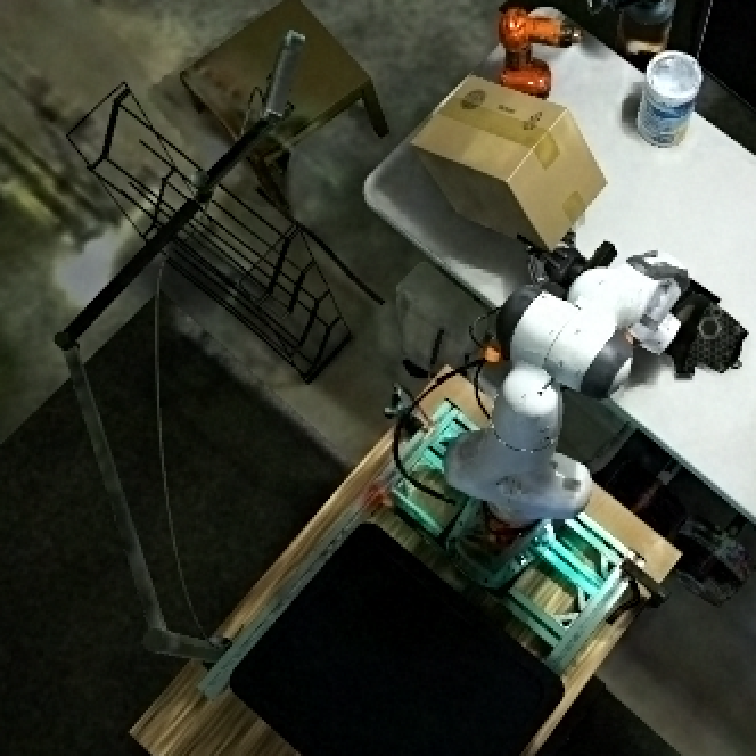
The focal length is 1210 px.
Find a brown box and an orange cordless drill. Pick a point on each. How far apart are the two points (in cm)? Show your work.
Brown box: at (536, 155), depth ~ 219.5 cm
Orange cordless drill: at (513, 33), depth ~ 235.7 cm
Difference across the image ~ 25.5 cm
Depth difference = 235.7 - 219.5 = 16.2 cm
Straight-line distance = sqrt(difference across the image**2 + depth difference**2) = sqrt(25.5**2 + 16.2**2) = 30.2 cm
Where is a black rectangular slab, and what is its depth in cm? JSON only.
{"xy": [447, 727], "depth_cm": 208.7}
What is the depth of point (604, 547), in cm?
234.1
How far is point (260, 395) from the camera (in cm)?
320.7
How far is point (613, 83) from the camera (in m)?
2.599
